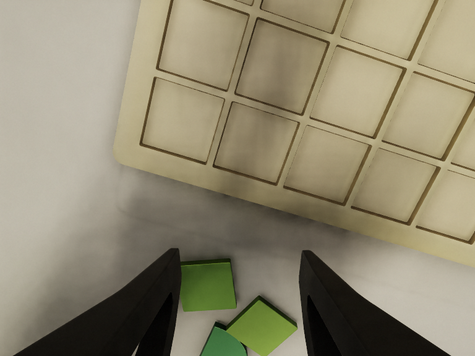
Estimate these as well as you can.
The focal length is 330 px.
Measured at the fingertips, my distance to point (170, 170) is 4.6 cm.
For the fingers to line up with the green square @ (203, 277), the hand should shift 1.7 cm to the left.
To line up with point (385, 122), the gripper must shift right.
Moving straight along its axis, the tool tip reaches the level of the green square @ (203, 277) after 2.5 cm.
Centering the claw on point (231, 21) means moving it 0.4 cm to the left and 7.4 cm up.
